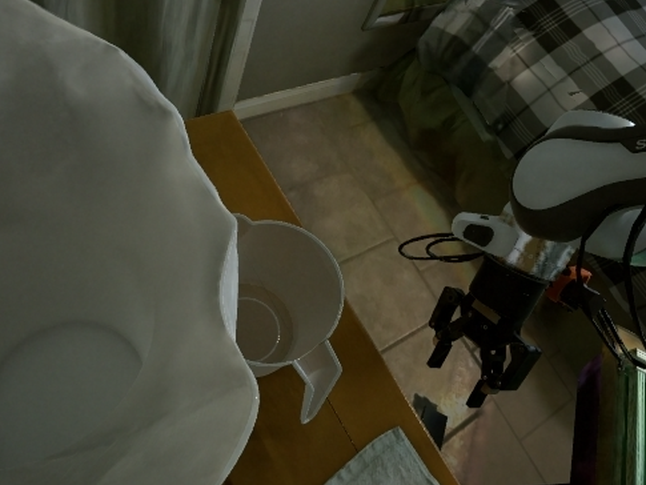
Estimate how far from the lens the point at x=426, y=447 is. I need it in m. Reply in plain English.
Somewhere near 0.53 m.
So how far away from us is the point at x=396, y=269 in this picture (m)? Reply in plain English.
Around 1.70 m.
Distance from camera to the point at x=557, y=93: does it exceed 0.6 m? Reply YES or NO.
YES
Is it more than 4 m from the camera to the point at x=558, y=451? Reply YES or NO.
NO
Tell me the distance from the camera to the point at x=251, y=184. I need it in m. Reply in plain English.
The point at x=251, y=184 sits about 0.61 m away.
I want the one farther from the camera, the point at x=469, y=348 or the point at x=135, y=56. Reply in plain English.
The point at x=469, y=348 lies farther out.
